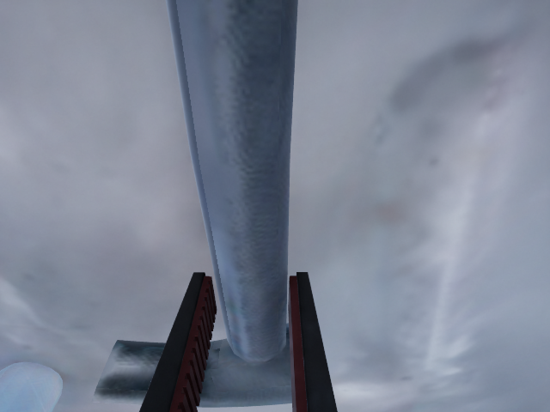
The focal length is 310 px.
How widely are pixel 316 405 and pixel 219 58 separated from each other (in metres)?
0.094

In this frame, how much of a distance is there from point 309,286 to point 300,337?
0.073ft

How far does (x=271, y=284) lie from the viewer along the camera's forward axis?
0.125m

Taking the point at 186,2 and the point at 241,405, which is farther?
the point at 241,405

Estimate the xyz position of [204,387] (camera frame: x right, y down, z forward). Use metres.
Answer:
(-0.036, 0.095, 0.162)

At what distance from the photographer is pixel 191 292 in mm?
118

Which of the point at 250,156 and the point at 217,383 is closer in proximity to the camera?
the point at 250,156

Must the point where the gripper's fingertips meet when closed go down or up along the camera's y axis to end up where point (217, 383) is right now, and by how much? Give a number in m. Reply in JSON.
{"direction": "down", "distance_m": 0.054}

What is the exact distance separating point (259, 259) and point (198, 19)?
0.077 meters

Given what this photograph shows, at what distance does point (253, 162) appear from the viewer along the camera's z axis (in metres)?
0.092

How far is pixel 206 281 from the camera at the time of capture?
0.406ft

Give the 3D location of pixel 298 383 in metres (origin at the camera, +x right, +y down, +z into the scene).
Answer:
(0.007, 0.052, 0.091)

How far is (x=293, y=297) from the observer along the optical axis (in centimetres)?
11.7

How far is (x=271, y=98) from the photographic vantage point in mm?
84

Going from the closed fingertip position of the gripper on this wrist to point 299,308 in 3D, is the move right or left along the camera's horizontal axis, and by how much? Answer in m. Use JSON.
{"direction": "right", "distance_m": 0.019}

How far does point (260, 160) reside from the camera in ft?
0.304

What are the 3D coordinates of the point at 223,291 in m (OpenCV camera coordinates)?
(-0.022, 0.036, 0.132)

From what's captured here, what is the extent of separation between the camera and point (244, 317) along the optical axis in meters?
0.134

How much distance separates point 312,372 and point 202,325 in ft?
0.136

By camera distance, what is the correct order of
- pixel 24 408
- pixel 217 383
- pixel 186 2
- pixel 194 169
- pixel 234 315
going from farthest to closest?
pixel 24 408, pixel 217 383, pixel 234 315, pixel 194 169, pixel 186 2

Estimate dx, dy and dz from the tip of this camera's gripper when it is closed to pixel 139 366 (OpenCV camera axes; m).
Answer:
(-0.060, 0.046, 0.030)

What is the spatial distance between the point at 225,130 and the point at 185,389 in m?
0.076

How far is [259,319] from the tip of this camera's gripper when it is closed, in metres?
0.012

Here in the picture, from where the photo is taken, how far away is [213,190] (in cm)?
10.1

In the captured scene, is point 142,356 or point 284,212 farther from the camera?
point 142,356

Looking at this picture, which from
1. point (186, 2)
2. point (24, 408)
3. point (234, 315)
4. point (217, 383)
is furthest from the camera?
point (24, 408)
